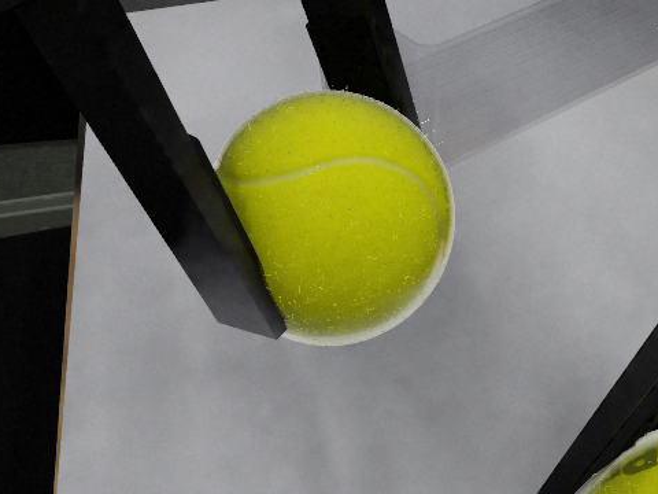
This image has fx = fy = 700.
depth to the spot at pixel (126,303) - 12 inches
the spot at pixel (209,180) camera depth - 6 inches
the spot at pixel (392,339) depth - 11 inches
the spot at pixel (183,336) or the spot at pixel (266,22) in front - the spot at pixel (183,336)
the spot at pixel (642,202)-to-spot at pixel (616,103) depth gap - 2 inches
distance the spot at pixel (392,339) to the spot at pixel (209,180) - 6 inches
